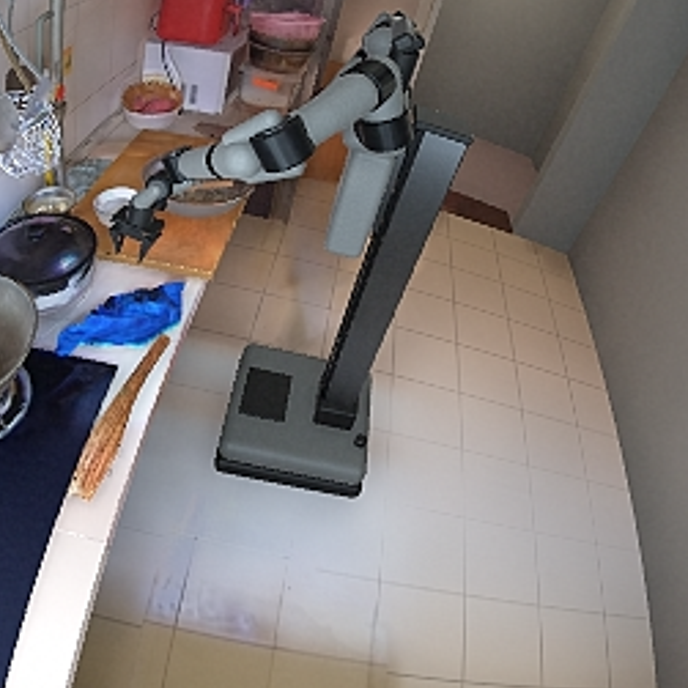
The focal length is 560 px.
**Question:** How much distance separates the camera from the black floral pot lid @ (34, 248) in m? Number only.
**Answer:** 1.07

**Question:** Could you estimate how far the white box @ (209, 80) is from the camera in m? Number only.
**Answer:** 1.86

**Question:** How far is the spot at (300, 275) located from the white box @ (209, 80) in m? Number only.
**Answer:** 1.04

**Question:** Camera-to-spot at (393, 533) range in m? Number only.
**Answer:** 1.81

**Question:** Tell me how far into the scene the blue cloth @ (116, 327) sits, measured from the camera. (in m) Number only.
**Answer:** 1.14

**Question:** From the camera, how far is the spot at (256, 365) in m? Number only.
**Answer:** 1.91

